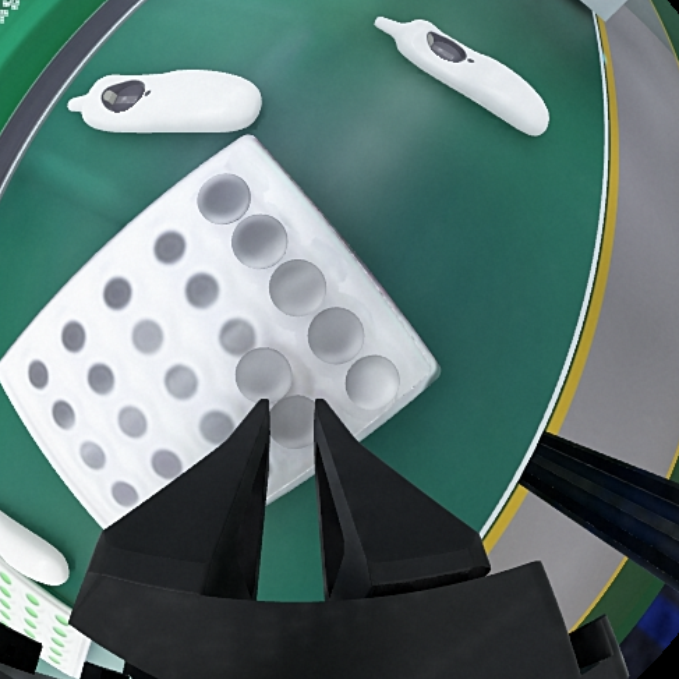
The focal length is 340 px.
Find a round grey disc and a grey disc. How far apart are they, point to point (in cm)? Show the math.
Round grey disc: pixel (294, 432), depth: about 11.7 cm
Grey disc: pixel (307, 290), depth: about 11.7 cm
Gap across the image: about 5.0 cm
Depth gap = 11.7 - 11.7 = 0.0 cm
Total distance = sqrt(gap across the image^2 + depth gap^2) = sqrt(5.0^2 + 0.0^2) = 5.0 cm
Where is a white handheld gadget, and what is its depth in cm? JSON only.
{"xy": [170, 102], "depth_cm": 13.2}
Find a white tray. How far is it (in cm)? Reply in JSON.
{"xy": [119, 346], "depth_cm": 11.9}
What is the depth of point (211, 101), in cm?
13.2
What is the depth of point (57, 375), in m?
0.119
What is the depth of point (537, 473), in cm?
41.6
